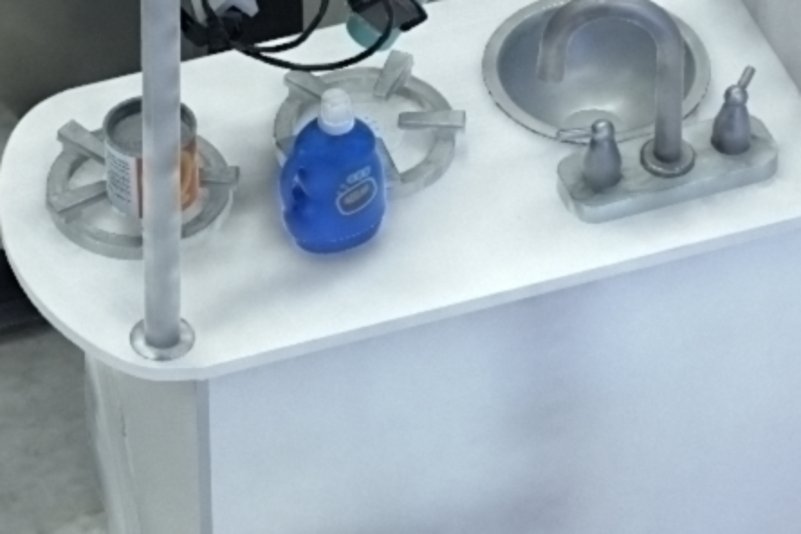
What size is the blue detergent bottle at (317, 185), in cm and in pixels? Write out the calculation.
Physical span: about 7.5 cm
Edges: (278, 185), (383, 185)
Span in pixels = 383 - 278 = 105 px
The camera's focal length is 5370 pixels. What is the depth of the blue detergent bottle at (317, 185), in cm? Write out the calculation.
Distance = focal length * physical span / span in pixels = 5370 * 7.5 / 105 = 383.6 cm
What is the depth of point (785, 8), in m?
3.848
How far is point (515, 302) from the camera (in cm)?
373.0
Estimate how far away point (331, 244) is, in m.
3.728
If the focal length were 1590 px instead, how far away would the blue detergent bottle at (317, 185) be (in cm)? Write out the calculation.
Distance = focal length * physical span / span in pixels = 1590 * 7.5 / 105 = 113.6 cm
